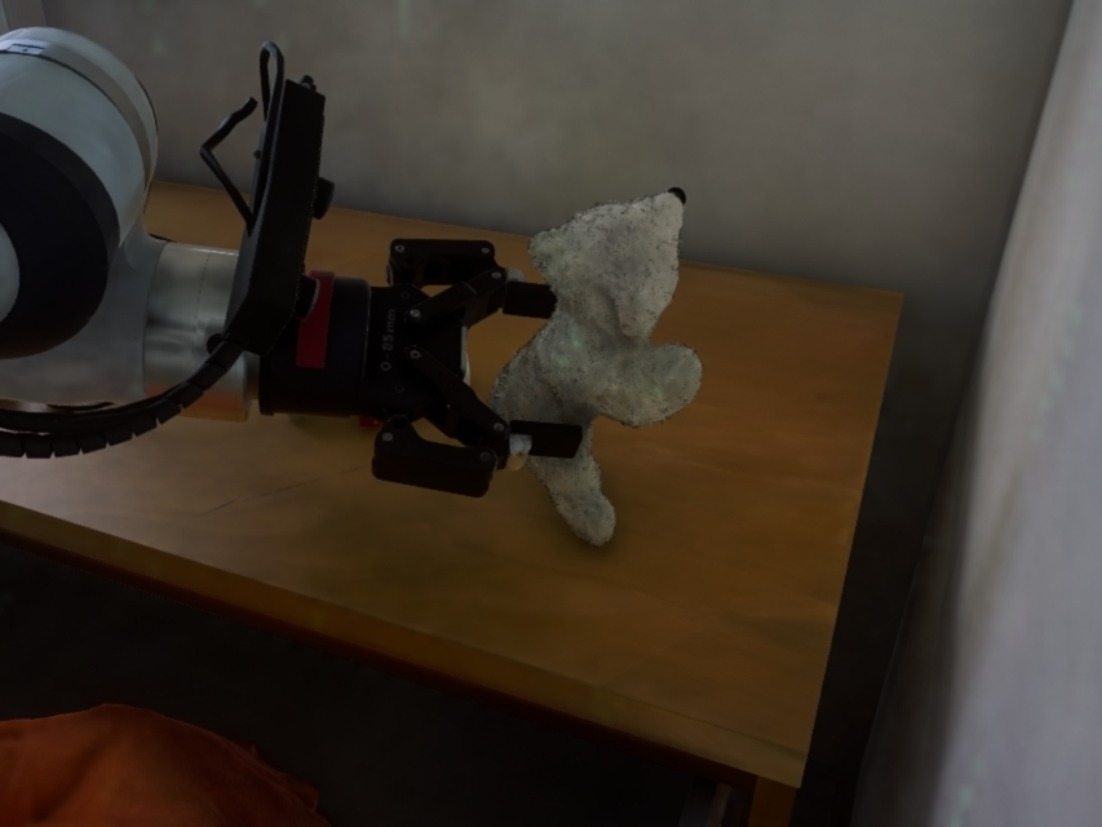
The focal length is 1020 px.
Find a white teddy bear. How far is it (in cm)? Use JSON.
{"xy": [602, 314], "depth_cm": 48.9}
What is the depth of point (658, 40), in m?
0.83
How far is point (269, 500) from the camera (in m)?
0.60
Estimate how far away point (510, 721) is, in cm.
74.2
